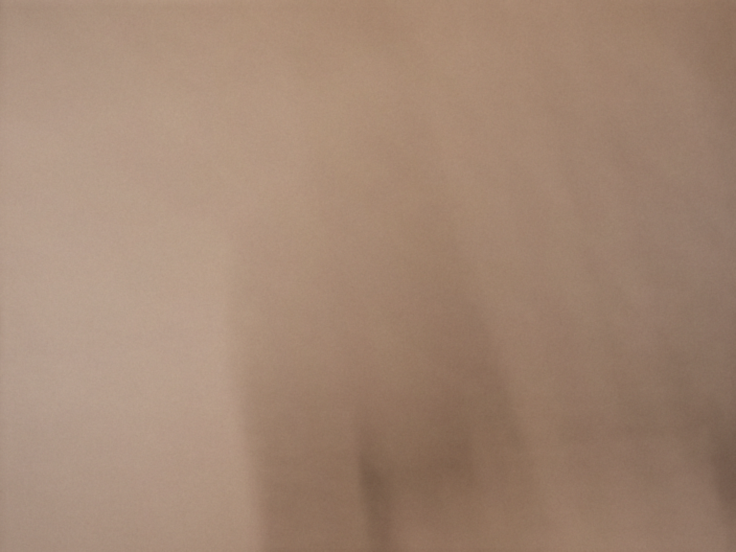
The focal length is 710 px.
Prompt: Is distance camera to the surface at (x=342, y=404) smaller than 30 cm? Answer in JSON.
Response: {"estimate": true}

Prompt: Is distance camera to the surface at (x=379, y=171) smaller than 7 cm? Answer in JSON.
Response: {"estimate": false}

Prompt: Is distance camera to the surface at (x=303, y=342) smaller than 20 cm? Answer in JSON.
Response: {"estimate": true}

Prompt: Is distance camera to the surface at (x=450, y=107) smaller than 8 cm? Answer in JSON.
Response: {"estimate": false}

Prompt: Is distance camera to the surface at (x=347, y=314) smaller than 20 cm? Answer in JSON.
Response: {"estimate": true}

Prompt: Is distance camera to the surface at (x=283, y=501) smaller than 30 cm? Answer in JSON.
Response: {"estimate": true}

